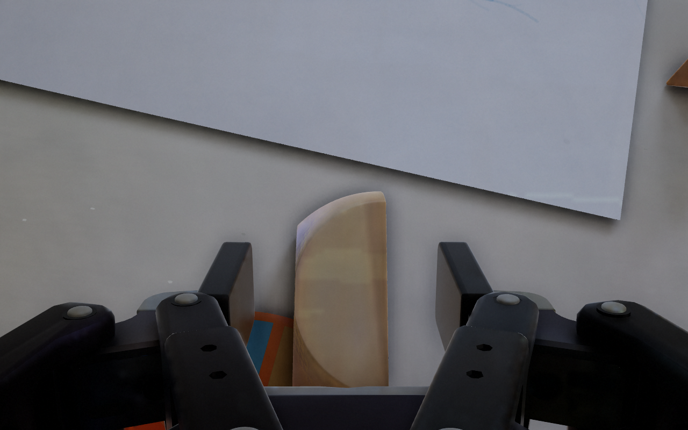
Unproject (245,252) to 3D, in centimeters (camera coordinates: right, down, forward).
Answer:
(-2.3, 0.9, 17.5)

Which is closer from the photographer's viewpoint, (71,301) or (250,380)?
(250,380)

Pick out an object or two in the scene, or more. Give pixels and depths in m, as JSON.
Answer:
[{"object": "light wooden block", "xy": [337, 294], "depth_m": 0.190}]

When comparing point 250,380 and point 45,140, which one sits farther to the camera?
point 45,140

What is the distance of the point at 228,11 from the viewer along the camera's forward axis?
24.3 centimetres

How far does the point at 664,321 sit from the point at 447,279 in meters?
0.050

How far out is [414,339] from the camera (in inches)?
8.35

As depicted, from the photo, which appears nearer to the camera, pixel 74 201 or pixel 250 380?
pixel 250 380

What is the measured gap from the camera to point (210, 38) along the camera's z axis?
23.9cm

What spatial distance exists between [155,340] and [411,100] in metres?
0.127

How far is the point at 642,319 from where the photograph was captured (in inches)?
5.20

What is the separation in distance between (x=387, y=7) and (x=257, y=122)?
0.059 m

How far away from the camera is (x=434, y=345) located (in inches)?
8.33

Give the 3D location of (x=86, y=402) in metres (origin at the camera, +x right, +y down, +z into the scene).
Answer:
(-0.046, 0.034, 0.133)

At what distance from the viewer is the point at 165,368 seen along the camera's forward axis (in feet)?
0.397

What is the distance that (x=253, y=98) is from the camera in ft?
0.764

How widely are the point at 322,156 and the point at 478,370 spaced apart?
5.22 inches

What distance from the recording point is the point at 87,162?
22.8 centimetres
